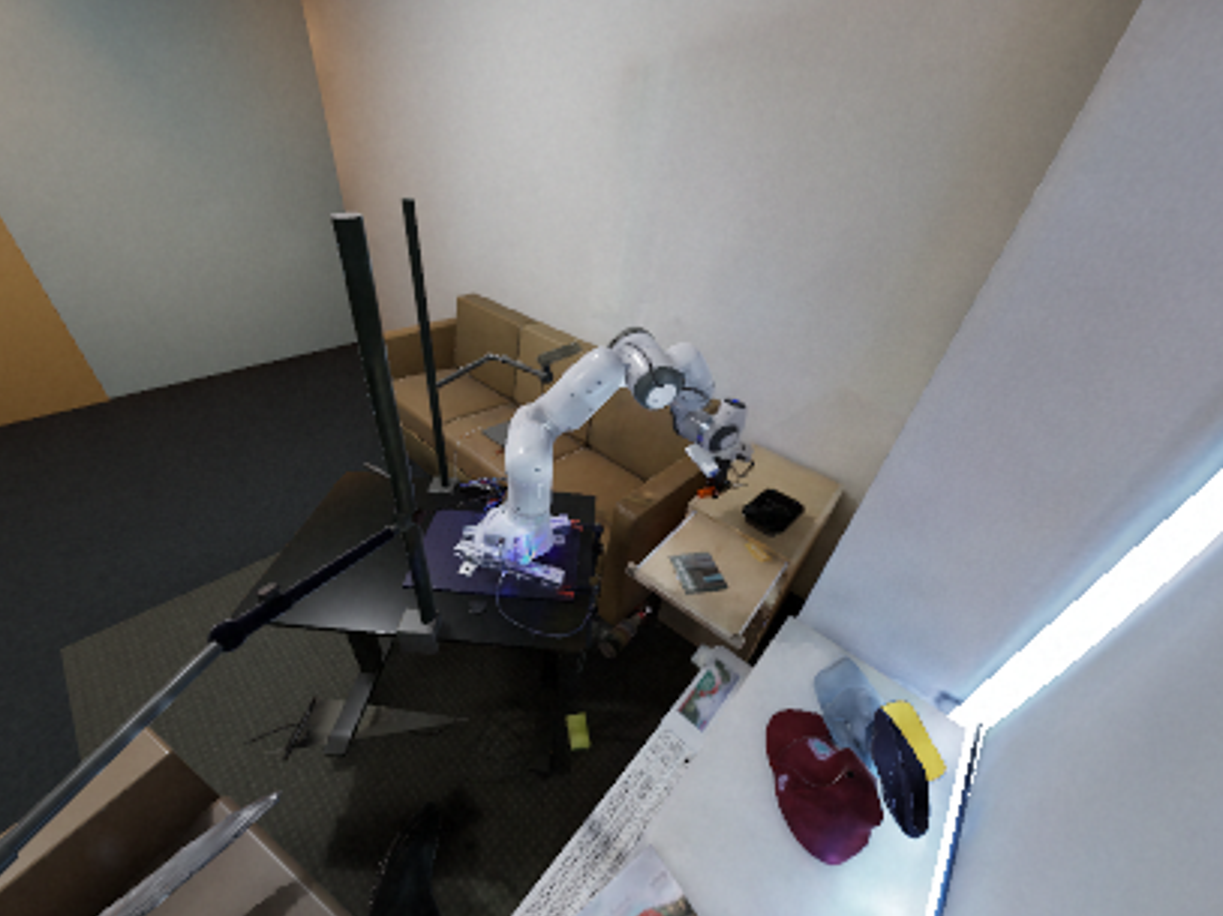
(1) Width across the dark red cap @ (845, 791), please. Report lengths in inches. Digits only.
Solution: 6.6
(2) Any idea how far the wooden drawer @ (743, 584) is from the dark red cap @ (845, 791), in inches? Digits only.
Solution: 25.3
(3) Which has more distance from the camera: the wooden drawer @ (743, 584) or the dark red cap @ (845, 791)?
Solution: wooden drawer
